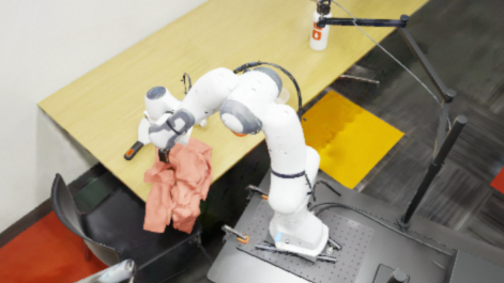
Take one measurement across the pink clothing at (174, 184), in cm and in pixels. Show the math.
Actual size ≈ 23.5 cm
Endpoints: (153, 184), (209, 186)
Apparent size = √((209 − 153)² + (186 − 184)²) = 56 px
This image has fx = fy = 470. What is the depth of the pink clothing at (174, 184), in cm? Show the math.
Depth = focal length × actual size / apparent size = 470 × 23.5 / 56 = 197.2 cm
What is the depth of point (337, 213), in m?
1.900
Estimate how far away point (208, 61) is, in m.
2.427
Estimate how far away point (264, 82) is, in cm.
129.2
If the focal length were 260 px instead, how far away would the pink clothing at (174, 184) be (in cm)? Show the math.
Depth = focal length × actual size / apparent size = 260 × 23.5 / 56 = 109.1 cm
